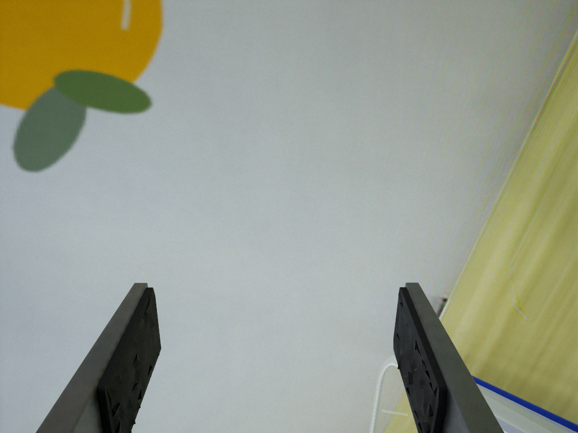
The range from the camera to the spot at pixel x=86, y=371 is 11.5 centimetres.
The vector from the spot at pixel x=412, y=339 to the spot at pixel x=486, y=423 has a length of 3.4 centimetres.
The distance of the spot at pixel x=468, y=378 from the spot at pixel x=417, y=304 is about 3.0 centimetres.
